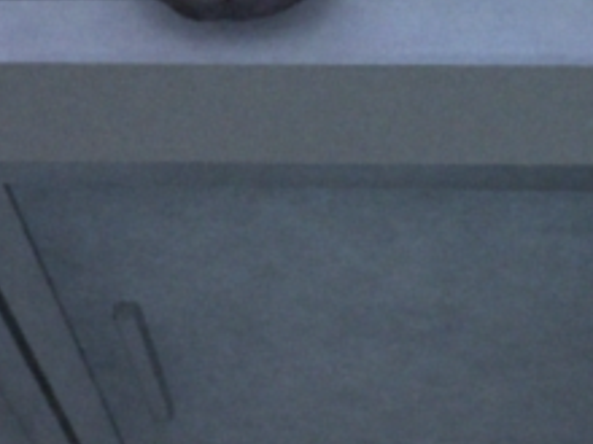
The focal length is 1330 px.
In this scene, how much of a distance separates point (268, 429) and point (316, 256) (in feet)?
0.525

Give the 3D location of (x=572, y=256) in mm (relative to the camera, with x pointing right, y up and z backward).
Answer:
(97, -12, -465)

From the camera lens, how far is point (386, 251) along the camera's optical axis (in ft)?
1.538

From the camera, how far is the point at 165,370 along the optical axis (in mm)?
561

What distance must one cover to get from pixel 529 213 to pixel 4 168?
0.172 meters

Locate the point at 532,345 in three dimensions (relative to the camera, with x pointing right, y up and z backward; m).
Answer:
(0.094, -0.049, -0.525)

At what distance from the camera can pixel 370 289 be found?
19.40 inches

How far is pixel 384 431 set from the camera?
607 mm

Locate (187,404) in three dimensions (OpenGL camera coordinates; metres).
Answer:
(-0.048, -0.081, -0.591)

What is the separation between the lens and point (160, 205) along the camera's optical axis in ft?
1.480

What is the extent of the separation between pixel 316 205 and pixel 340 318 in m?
0.081

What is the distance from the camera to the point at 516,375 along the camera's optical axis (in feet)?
1.802

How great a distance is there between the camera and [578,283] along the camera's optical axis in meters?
0.481

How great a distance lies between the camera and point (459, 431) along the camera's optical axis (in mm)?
602

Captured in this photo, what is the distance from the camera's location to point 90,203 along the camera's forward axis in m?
0.452
